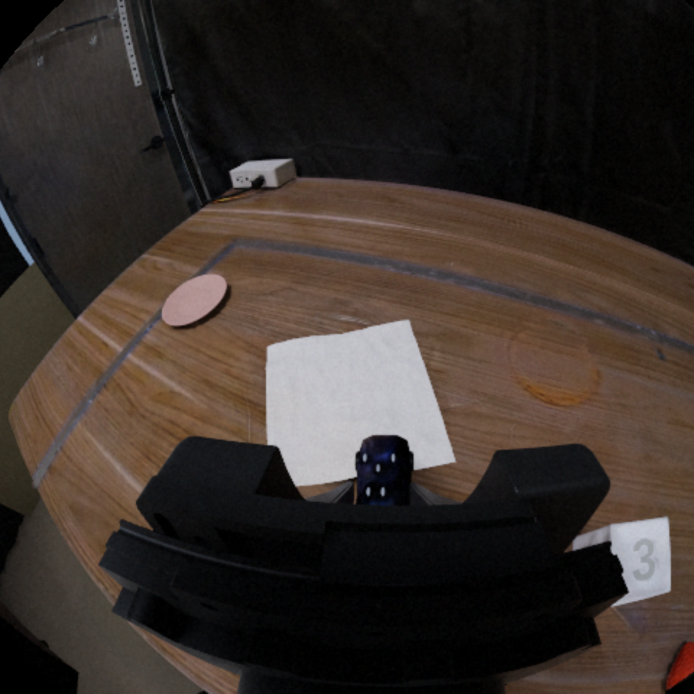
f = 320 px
Input: Need the left-right offset of the pink disc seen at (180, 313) wrt the fingertips. (in m)
Output: Left 0.259 m.
Input: which way in the cam pic up or down so the jaws face the pink disc
Output: Up.
Input: How far away does the pink disc sit from the point where this was shot (m)?
Output: Around 0.358 m.
